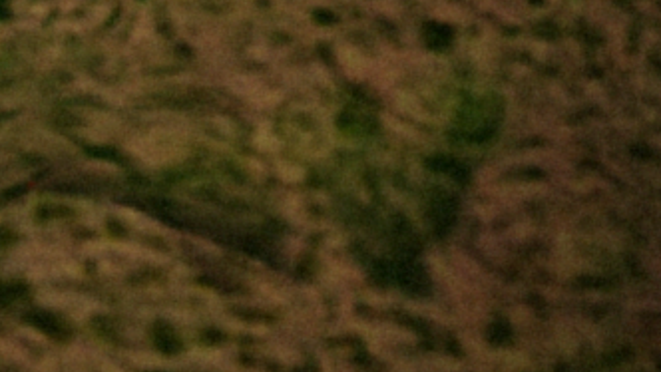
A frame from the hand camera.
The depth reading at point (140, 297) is 104mm.
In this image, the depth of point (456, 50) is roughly 114mm.
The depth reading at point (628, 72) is 113mm.
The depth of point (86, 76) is 113mm.
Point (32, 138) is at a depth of 110mm.
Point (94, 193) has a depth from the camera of 108mm.
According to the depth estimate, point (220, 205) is 108mm from the camera.
